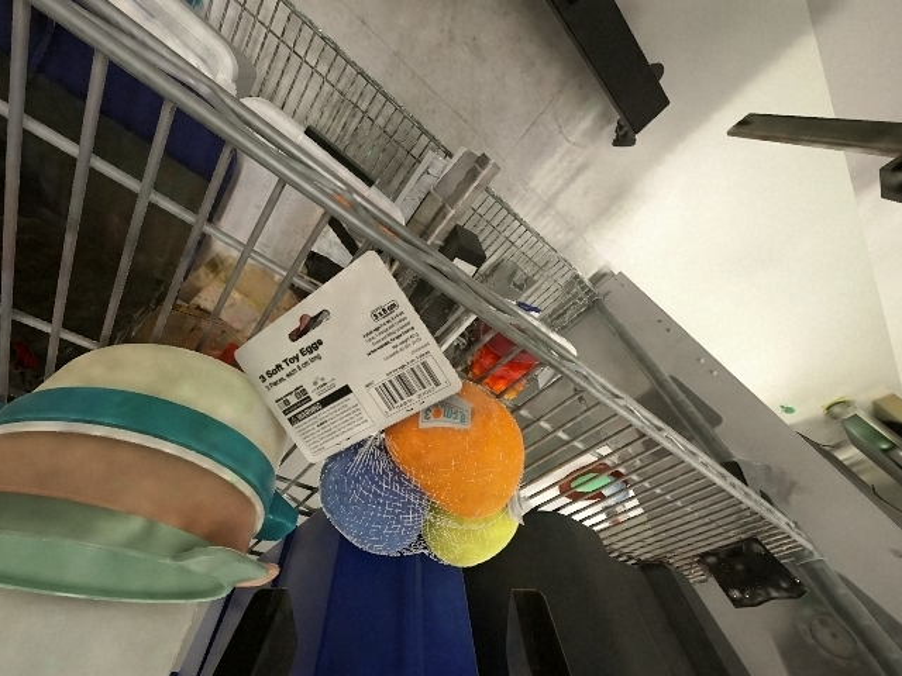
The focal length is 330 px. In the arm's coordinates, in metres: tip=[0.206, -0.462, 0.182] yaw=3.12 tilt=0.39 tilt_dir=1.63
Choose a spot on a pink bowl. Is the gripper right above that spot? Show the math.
Pink bowl: at (186, 490)
Where the gripper would land: (407, 354)
Gap right in the picture ≈ -0.088 m
Gap up in the picture ≈ -0.027 m
Picture right, in the arm's axes = (cos(yaw), sin(yaw)) = (cos(3.12), sin(3.12)) = (-1.000, 0.022)
Picture up, in the arm's axes = (-sin(yaw), cos(yaw)) = (-0.022, -1.000)
Move = gap right × picture right + gap up × picture up = -0.088 × (-1.000, 0.022) + (-0.027) × (-0.022, -1.000) = (0.089, 0.025) m
Target = tip + move = (0.206, -0.462) + (0.089, 0.025) = (0.295, -0.437) m
Distance to move = √(0.089² + 0.025²) = 0.092 m
Lined up (within 0.02 m)? 0.092 ≥ 0.02, so no
